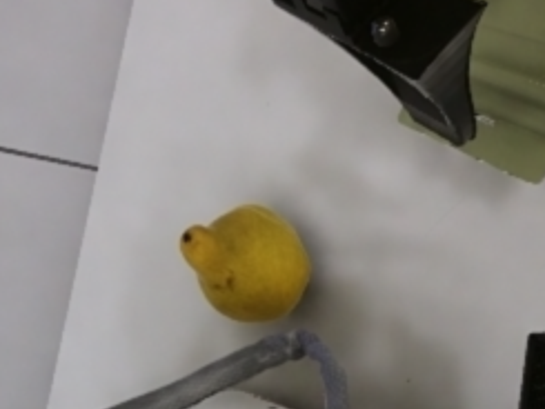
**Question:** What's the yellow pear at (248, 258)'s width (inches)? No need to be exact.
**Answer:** Roughly 3 inches.

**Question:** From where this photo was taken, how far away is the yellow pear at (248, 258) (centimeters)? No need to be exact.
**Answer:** Roughly 37 centimeters from the viewpoint.

